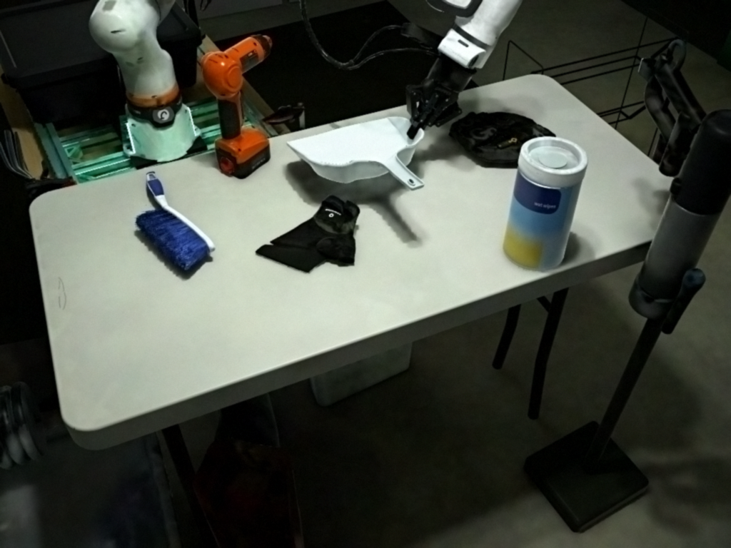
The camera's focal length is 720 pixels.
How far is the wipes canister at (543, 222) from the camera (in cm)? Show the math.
Real span ~ 10.7 cm
Endpoints: (508, 214), (570, 228)
Span in the image = sqrt((570 - 508)**2 + (228 - 214)**2) = 64 px
Depth = focal length * real span / span in the image = 720 * 10.7 / 64 = 120.4 cm
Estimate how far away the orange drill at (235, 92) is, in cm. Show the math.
Real span ~ 26.2 cm
Endpoints: (234, 176), (236, 44)
Span in the image = sqrt((236 - 234)**2 + (176 - 44)**2) = 132 px
Depth = focal length * real span / span in the image = 720 * 26.2 / 132 = 142.9 cm
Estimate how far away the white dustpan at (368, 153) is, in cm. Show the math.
Real span ~ 22.9 cm
Endpoints: (295, 153), (413, 153)
Span in the image = 413 - 295 = 118 px
Depth = focal length * real span / span in the image = 720 * 22.9 / 118 = 139.7 cm
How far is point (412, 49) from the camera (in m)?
1.298
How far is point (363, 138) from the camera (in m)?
1.456
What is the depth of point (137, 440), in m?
1.730
